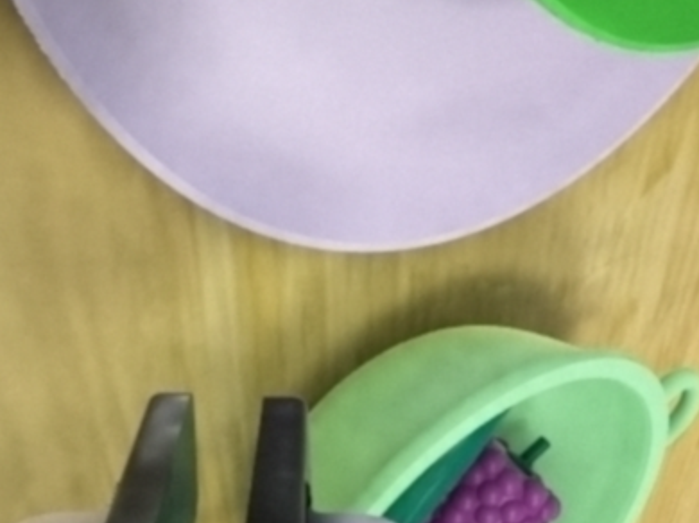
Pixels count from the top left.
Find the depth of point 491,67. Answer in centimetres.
24.1
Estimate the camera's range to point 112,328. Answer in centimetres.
21.2
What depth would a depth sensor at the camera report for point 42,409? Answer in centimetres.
21.2
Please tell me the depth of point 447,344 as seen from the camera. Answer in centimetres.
25.5
